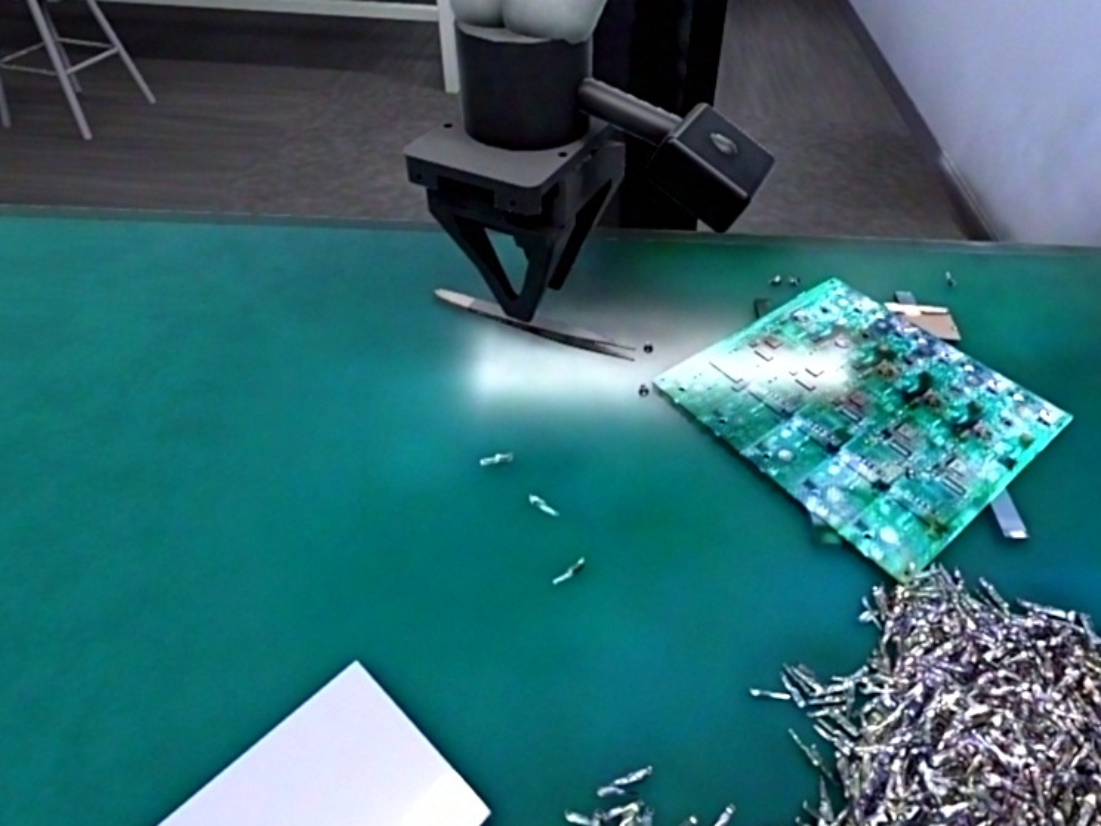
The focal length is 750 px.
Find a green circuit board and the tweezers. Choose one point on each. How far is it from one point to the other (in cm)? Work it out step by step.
Green circuit board: pixel (768, 376), depth ≈ 38.4 cm
Tweezers: pixel (563, 335), depth ≈ 40.0 cm
Difference in the image plane ≈ 10.8 cm
Depth difference = 40.0 - 38.4 = 1.6 cm
Total distance = √(difference in the image plane² + depth difference²) = √(10.8² + 1.6²) = 10.9 cm
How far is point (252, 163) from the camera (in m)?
2.079
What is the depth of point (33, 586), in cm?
28.5
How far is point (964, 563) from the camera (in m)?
0.311
